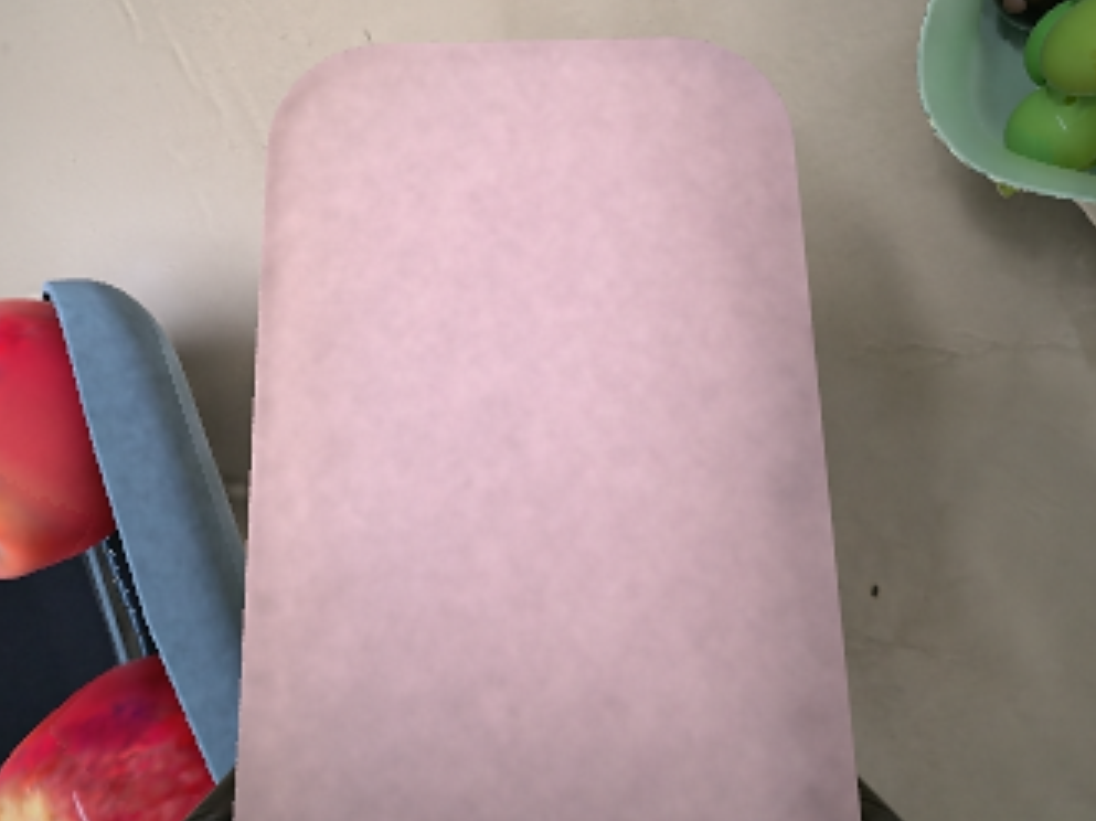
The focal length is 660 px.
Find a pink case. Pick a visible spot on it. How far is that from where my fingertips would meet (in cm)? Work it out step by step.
Where the fingertips would meet: at (538, 776), depth ≈ 9.3 cm
Pink case: at (561, 478), depth ≈ 7.7 cm
Forward = object depth − fingertip depth = 7.7 − 9.3 = -1.6 cm
Right of the fingertips ≈ 0.2 cm
Down from the fingertips ≈ -4.4 cm
Straight-line distance = √(forward² + right² + down²) = √((-1.6)² + 0.2² + (-4.4)²) = 4.7 cm
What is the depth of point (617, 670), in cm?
7.3
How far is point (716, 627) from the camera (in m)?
0.074
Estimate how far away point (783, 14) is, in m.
0.196
